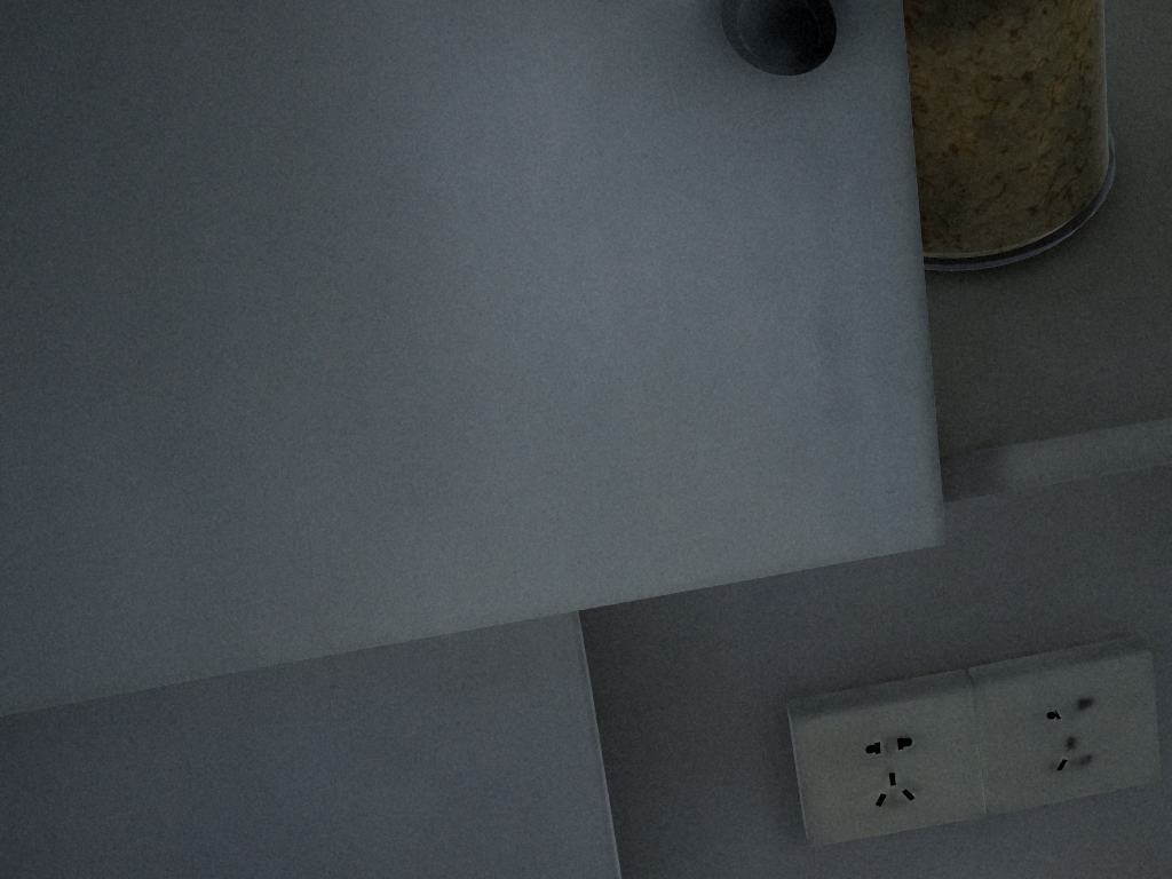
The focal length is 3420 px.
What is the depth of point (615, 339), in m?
0.937
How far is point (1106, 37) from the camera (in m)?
1.162
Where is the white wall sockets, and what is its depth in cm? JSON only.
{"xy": [909, 782], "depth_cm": 160.0}
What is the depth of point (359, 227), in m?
0.902
